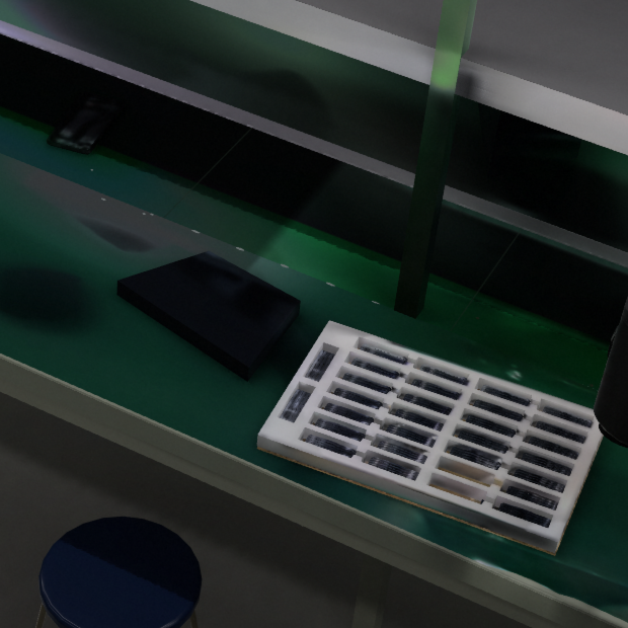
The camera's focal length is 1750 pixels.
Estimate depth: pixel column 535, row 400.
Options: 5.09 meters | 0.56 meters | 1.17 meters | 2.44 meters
2.44 meters
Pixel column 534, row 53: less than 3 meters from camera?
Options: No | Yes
Yes
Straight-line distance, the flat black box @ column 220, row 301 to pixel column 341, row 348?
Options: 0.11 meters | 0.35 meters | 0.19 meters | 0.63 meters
0.19 meters
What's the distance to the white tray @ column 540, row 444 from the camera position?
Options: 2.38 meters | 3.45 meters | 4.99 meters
2.38 meters
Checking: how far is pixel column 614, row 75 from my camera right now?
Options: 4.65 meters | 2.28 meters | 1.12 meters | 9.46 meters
2.28 meters
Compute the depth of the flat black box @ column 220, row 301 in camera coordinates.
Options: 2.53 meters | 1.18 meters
2.53 meters
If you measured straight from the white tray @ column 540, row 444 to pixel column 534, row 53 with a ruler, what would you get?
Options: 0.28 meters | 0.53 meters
0.53 meters
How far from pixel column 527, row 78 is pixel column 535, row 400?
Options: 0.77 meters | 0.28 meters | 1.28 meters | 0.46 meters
0.46 meters
